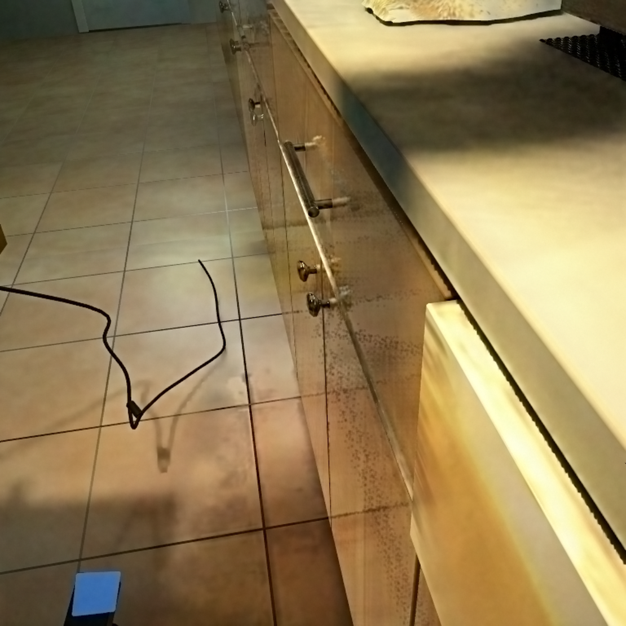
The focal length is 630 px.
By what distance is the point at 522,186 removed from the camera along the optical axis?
0.325 metres

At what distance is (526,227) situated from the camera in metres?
0.289

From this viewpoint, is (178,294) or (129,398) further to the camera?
(178,294)

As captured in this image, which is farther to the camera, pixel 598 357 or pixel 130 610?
pixel 130 610

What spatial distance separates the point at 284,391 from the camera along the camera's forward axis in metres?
1.562

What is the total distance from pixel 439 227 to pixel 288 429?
1188 millimetres

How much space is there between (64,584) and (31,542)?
0.440ft

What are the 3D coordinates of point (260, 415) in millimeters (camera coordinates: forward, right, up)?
(1499, -126, -245)

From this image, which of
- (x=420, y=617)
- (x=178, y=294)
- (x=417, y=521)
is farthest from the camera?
(x=178, y=294)

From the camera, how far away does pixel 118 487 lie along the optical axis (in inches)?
52.92

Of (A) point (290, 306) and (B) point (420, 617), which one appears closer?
(B) point (420, 617)

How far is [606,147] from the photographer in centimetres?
36.0

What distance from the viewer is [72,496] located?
4.360 ft

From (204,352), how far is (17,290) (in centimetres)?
67.3

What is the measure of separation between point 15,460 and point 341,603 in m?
0.808

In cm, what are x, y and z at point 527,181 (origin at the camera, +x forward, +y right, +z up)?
(32.9, 11.3, 6.9)

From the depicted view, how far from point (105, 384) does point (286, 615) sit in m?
0.793

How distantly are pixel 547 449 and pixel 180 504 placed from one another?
1170 millimetres

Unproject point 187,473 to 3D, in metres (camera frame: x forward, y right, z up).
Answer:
(1.366, -0.273, -0.350)

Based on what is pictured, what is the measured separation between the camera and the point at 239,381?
1.599 meters

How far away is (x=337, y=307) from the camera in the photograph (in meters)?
0.702

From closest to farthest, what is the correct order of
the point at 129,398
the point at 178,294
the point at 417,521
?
1. the point at 417,521
2. the point at 129,398
3. the point at 178,294

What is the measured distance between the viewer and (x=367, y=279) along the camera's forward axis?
523mm
